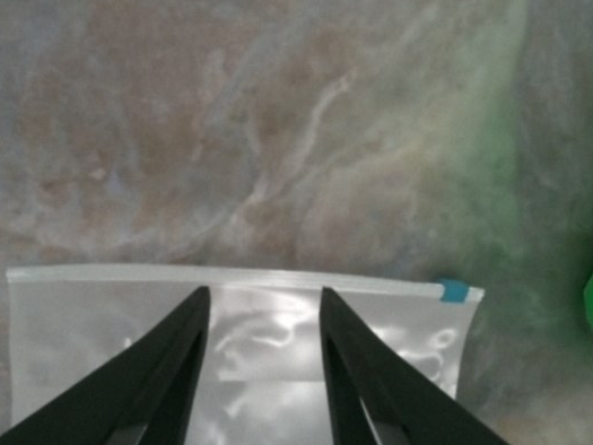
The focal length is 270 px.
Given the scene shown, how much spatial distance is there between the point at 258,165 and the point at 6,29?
0.142 meters

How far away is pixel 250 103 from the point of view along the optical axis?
0.454ft

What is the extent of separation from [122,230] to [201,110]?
0.261 ft

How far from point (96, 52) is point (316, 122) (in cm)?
11.9

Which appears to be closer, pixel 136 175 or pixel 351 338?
pixel 351 338

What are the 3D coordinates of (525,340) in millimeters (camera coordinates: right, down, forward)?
(145, 74, 189)

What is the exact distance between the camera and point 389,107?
15.0cm

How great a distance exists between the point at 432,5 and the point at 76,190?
0.708 ft

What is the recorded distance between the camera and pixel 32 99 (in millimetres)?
123

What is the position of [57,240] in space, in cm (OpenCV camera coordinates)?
(-13.2, 0.9, 13.7)

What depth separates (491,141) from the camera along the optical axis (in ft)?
0.530

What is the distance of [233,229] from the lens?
0.490 ft

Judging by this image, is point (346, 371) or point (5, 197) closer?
point (346, 371)

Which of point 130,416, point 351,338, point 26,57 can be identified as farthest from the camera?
point 26,57

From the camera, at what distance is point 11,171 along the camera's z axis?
0.127 metres

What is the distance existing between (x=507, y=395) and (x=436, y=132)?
178 mm

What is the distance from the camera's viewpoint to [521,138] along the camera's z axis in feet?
0.537

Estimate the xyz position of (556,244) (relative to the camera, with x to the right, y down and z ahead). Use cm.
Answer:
(15.8, 1.2, 17.9)

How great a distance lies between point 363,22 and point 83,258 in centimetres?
20.0

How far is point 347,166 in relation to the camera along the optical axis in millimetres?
152

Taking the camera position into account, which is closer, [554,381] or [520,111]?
[520,111]

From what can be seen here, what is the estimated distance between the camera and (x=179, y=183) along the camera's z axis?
0.141m

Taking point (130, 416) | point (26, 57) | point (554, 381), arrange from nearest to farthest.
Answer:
point (130, 416) → point (26, 57) → point (554, 381)
